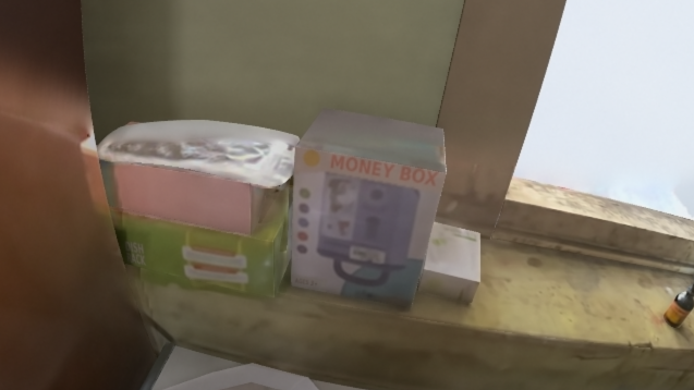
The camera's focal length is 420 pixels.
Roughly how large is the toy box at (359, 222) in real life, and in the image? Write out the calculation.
Actual size: about 18.6 cm
Endpoints: (346, 296), (378, 116)
Size in pixels = sqrt((378 - 346)^2 + (296 - 116)^2) = 183 px
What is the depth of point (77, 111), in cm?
26.0
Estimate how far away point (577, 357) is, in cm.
45.5
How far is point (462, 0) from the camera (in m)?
0.40
